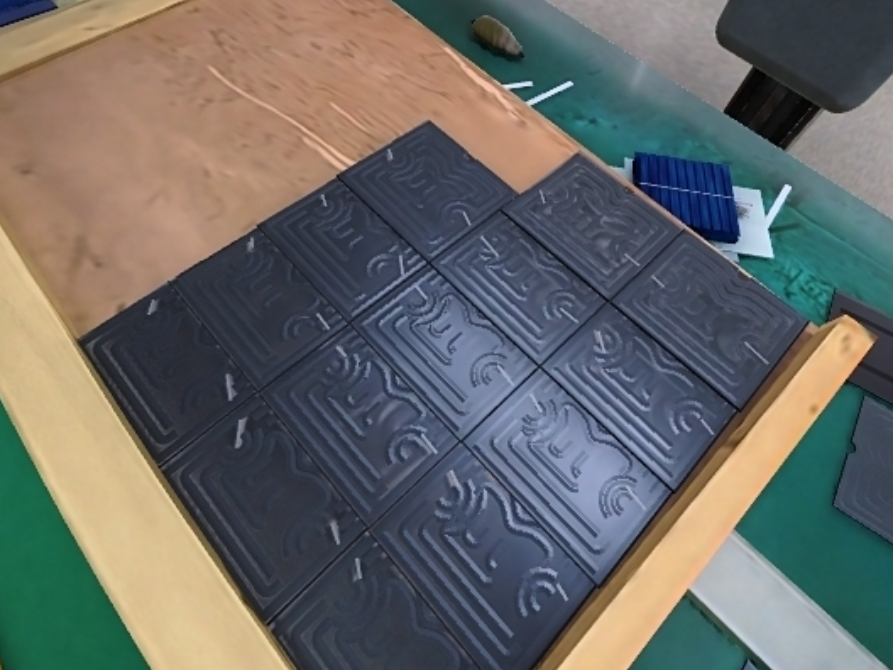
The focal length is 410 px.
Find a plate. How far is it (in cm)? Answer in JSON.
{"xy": [560, 455], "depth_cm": 18.2}
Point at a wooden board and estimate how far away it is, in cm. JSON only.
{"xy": [178, 158], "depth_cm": 24.1}
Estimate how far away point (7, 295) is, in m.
0.20
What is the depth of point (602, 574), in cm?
16.5
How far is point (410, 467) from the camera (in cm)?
17.8
